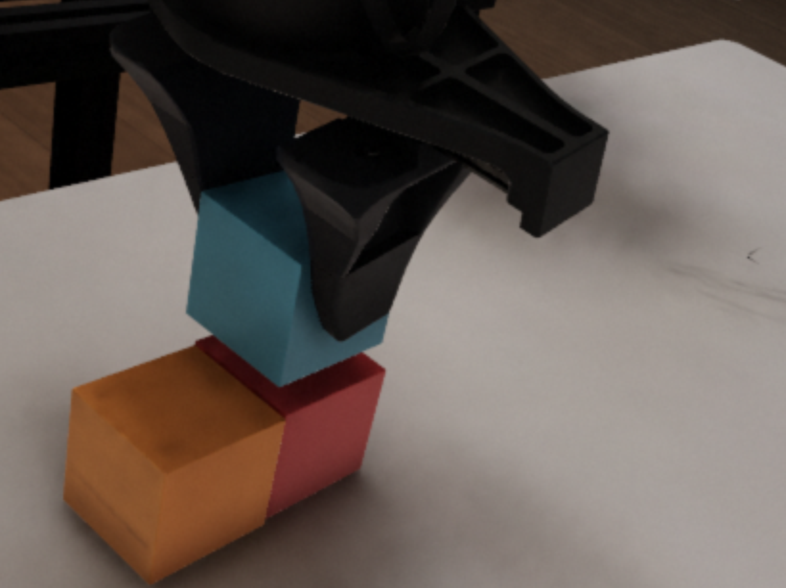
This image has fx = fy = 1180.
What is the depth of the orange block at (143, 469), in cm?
32.7
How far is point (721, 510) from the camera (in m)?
0.406
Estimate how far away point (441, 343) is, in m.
0.446
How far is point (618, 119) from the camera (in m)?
0.685
